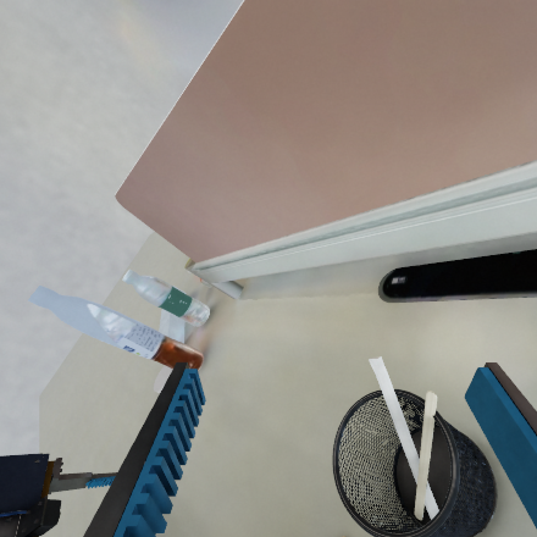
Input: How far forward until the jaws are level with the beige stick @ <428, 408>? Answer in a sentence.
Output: In the pointing direction, the distance still to close between the jaws and the beige stick @ <428, 408> is 54 mm.
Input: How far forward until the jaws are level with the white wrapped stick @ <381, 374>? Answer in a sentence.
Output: In the pointing direction, the distance still to close between the jaws and the white wrapped stick @ <381, 374> is 84 mm.
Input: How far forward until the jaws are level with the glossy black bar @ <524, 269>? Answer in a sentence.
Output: In the pointing direction, the distance still to close between the jaws and the glossy black bar @ <524, 269> is 194 mm.
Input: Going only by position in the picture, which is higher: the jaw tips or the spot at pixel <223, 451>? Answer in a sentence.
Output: The jaw tips are higher in the picture.
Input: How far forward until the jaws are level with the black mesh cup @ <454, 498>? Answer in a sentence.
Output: In the pointing direction, the distance still to close between the jaws and the black mesh cup @ <454, 498> is 8 mm.
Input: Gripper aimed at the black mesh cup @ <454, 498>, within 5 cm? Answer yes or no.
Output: No
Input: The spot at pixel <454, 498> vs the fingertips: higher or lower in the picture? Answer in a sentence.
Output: In the picture, the spot at pixel <454, 498> appears lower than the fingertips.
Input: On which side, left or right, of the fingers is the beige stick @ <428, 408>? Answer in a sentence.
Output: To bring the tool in line with the beige stick @ <428, 408>, nudge it right.
